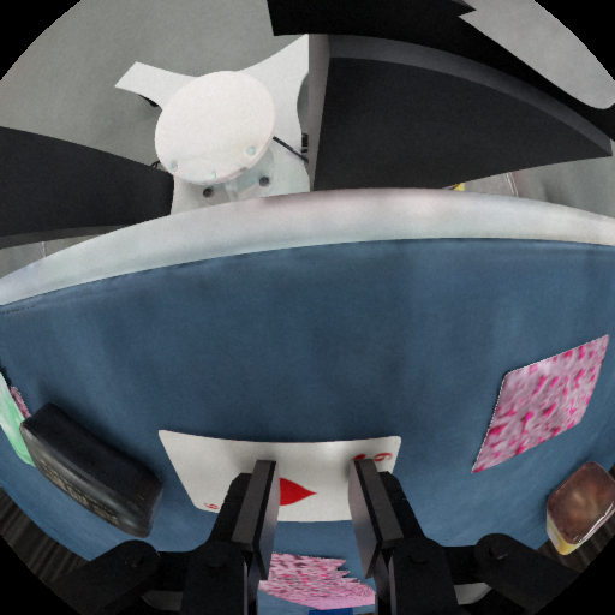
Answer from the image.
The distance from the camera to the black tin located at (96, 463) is 6.8 centimetres.
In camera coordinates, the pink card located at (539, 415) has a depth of 7.9 centimetres.
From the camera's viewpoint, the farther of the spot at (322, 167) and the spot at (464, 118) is the spot at (322, 167).
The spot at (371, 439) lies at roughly 7.7 centimetres from the camera.
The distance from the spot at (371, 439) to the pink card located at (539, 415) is 8.4 centimetres.
